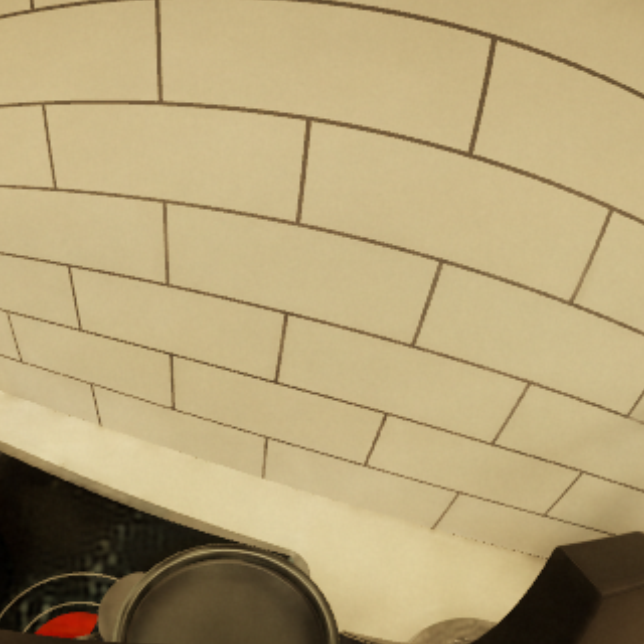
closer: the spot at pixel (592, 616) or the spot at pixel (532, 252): The spot at pixel (592, 616).
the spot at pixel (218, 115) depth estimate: 15 cm.
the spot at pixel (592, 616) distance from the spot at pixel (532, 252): 13 cm.
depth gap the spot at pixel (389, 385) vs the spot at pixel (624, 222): 6 cm.
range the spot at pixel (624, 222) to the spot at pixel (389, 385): 11 cm.
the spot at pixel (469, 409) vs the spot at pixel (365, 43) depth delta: 7 cm.
